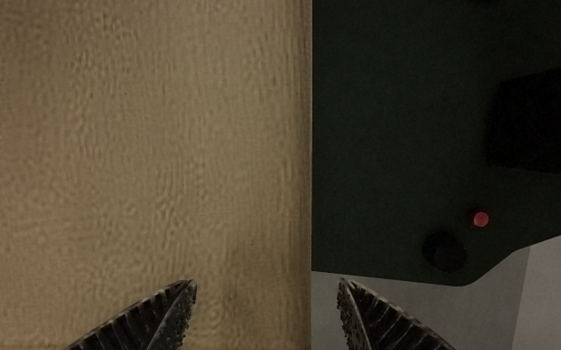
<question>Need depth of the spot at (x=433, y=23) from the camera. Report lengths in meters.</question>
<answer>From where the picture was taken, the spot at (x=433, y=23) is about 0.55 m away.</answer>
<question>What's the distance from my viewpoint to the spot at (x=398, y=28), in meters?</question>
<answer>The distance from the camera to the spot at (x=398, y=28) comes out to 0.55 m.</answer>
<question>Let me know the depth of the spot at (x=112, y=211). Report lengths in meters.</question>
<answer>The camera sees the spot at (x=112, y=211) at a depth of 0.12 m.</answer>
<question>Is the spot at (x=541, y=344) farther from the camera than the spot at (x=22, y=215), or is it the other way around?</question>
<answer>Depth comparison of the spot at (x=541, y=344) and the spot at (x=22, y=215): the farther is the spot at (x=541, y=344).</answer>
